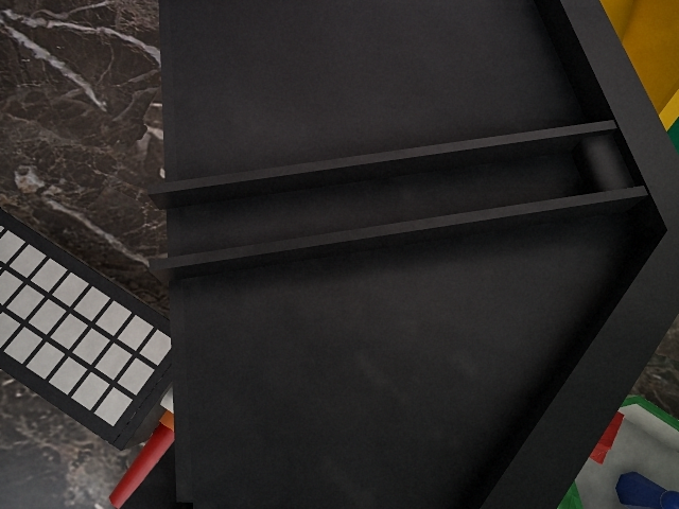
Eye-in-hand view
Input: the camera and the surface at <489, 126> less than 40 mm apart? Answer yes or no.
Output: No
Input: Along the viewing direction, how far away is the surface at <160, 336>?
Output: Approx. 181 mm
Input: which one is more distant the surface at <19, 227> or the surface at <351, 30>
Output: The surface at <19, 227>
Input: Check: the surface at <116, 19> nearer than 500 mm to camera? Answer yes or no.
Output: Yes
Input: Guess how far the surface at <76, 23> is from the lens.
Output: Approx. 274 mm
Input: Estimate the camera's range to the surface at <265, 142>.
Output: Approx. 76 mm
Input: What's the 3D distance the surface at <489, 126> to the surface at <351, 30>?
Output: Approx. 32 mm
